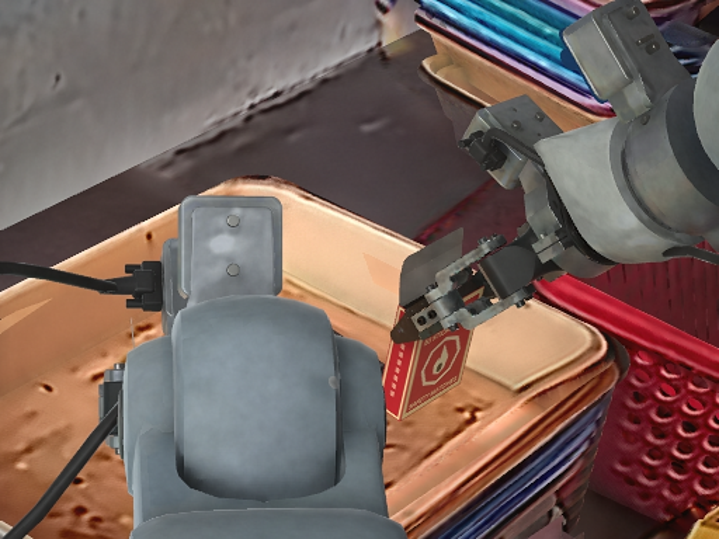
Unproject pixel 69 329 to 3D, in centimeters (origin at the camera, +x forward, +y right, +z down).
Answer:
(134.5, -20.0, 4.1)

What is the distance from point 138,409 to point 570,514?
2.322 feet

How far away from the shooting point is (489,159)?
104.1 centimetres

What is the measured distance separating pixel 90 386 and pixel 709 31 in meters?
0.84

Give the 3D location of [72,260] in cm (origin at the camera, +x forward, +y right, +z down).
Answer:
(135.4, -19.9, -0.6)

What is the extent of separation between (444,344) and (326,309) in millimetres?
278

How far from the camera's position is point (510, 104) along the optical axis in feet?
3.48

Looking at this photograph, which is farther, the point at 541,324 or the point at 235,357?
the point at 541,324

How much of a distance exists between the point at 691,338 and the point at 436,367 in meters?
0.26

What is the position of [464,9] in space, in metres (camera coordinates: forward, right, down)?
(1.910, 0.102, -0.255)

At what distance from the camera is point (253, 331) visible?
0.70 metres

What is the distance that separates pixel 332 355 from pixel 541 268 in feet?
1.17

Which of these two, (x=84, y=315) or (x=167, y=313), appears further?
(x=84, y=315)

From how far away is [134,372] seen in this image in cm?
70.9

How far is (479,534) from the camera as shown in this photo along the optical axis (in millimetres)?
1242

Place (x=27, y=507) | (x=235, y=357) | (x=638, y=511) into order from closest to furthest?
(x=235, y=357)
(x=27, y=507)
(x=638, y=511)

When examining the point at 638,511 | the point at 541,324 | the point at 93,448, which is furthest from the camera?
the point at 638,511

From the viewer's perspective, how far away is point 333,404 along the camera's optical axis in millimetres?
696

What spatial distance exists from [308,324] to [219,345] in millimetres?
35

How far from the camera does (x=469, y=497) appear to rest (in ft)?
3.93

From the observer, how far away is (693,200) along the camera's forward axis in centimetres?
95.2

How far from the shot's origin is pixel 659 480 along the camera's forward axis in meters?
1.45

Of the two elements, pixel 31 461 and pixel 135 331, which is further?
pixel 135 331
